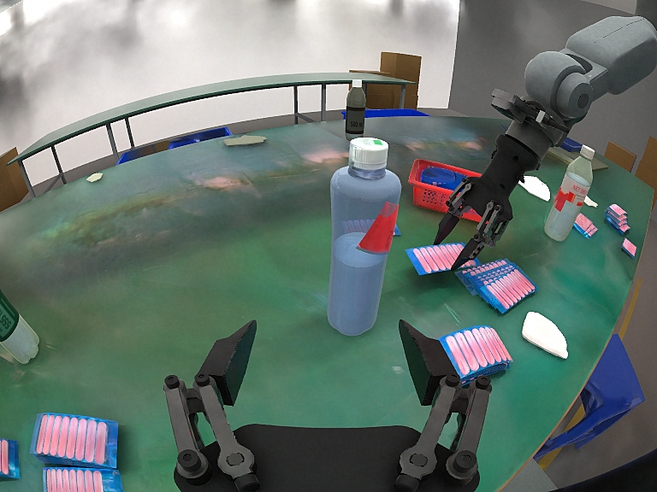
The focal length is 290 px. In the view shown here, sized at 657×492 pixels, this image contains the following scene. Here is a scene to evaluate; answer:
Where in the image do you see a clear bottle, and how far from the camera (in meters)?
(565, 198), 0.455 meters

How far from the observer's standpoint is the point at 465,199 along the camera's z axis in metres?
0.375

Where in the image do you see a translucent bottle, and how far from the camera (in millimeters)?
(362, 241), 246 millimeters

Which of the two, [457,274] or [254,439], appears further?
[457,274]

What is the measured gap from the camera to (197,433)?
0.091 meters

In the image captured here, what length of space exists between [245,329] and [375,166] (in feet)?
0.509

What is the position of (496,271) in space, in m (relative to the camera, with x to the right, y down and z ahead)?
(0.286, 0.043, 0.426)

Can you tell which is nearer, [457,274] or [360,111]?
[457,274]

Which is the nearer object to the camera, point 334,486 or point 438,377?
point 334,486

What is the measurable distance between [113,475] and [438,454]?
33.3 centimetres

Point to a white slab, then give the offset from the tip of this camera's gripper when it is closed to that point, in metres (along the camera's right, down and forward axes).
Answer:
(543, 333), offset (0.314, 0.082, 0.147)

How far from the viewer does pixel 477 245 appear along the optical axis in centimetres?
34.9

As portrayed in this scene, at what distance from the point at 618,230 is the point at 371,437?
101.4cm

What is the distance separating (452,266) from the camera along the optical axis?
15.05 inches

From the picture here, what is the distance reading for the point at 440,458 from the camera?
67 millimetres

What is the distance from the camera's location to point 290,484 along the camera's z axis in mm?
60

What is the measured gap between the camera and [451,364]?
113 mm

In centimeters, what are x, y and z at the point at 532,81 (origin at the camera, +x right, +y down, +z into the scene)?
(26.1, -21.1, 25.5)

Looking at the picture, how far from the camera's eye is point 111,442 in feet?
0.602

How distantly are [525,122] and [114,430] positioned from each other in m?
0.595
